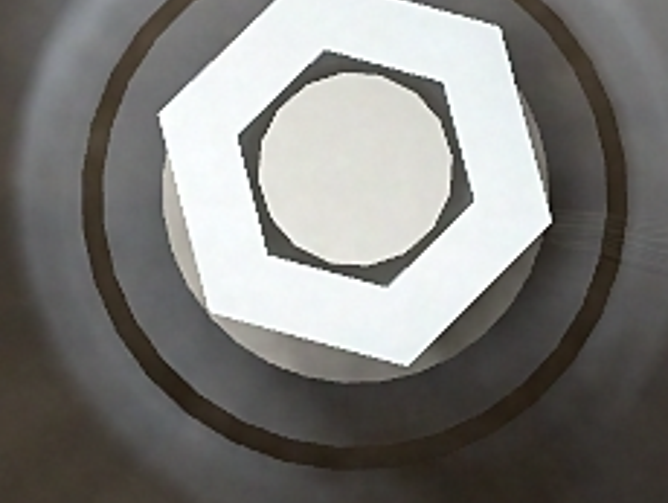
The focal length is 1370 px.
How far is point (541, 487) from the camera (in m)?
0.105
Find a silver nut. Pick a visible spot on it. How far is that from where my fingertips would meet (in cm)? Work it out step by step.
Where the fingertips would meet: pixel (375, 46), depth ≈ 10.5 cm
Silver nut: pixel (393, 321), depth ≈ 8.4 cm
Forward = object depth - fingertip depth = 8.4 - 10.5 = -2.1 cm
Right of the fingertips ≈ 0.1 cm
Down from the fingertips ≈ 2.0 cm
Straight-line distance = √(forward² + right² + down²) = √((-2.1)² + 0.1² + 2.0²) = 2.9 cm
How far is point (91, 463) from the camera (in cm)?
10.3
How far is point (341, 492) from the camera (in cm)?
10.4
